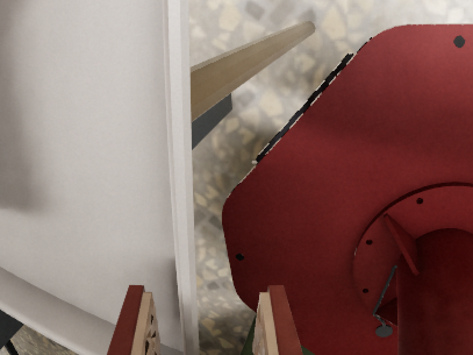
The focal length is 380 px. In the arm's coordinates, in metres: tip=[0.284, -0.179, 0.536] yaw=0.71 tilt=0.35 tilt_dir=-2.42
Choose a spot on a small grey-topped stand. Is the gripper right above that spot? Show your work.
Small grey-topped stand: at (243, 66)
Where the gripper would land: (334, 35)
Gap right in the picture ≈ -0.043 m
Gap up in the picture ≈ 0.022 m (as if seen from straight overhead; perspective puts the point's pixel below the landing spot)
Picture right, in the arm's axes = (cos(yaw), sin(yaw)) = (cos(0.71), sin(0.71)) = (0.758, 0.652)
Picture up, in the arm's axes = (-sin(yaw), cos(yaw)) = (-0.652, 0.758)
Move = gap right * picture right + gap up * picture up = -0.043 * (0.758, 0.652) + 0.022 * (-0.652, 0.758) = (-0.047, -0.011) m
Goal = tip + move = (0.284, -0.179) + (-0.047, -0.011) = (0.237, -0.190) m
Length of the move = sqrt((-0.047)^2 + (-0.011)^2) = 0.048 m
Lined up (within 0.02 m)? 0.048 >= 0.02, so no
